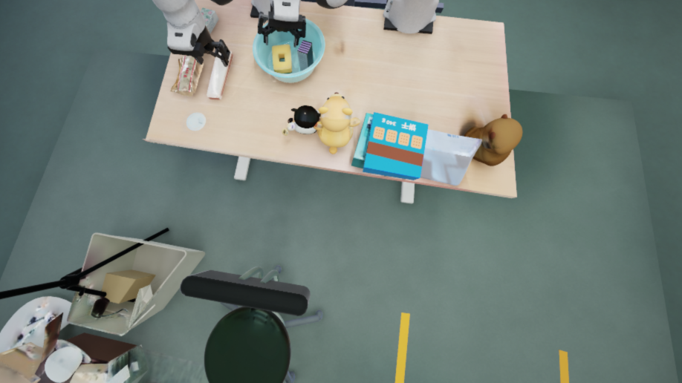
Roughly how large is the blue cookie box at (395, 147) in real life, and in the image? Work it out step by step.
Physical span ≈ 16.4 cm
Edges: (391, 176), (401, 118)
Span in pixels = √((401 - 391)² + (176 - 118)²) = 59 px
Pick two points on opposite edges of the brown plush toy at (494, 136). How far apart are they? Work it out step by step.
Physical span ≈ 11.6 cm
Edges: (488, 122), (504, 159)
Span in pixels = √((504 - 488)² + (159 - 122)²) = 40 px
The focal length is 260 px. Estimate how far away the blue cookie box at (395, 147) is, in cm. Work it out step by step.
Distance = focal length · physical span / span in pixels = 260 · 16.4 / 59 = 72.3 cm
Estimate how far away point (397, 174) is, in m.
0.675
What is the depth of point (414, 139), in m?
0.694
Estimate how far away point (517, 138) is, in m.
0.673
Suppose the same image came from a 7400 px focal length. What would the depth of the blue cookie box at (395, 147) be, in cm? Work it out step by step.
Distance = focal length · physical span / span in pixels = 7400 · 16.4 / 59 = 2056.9 cm
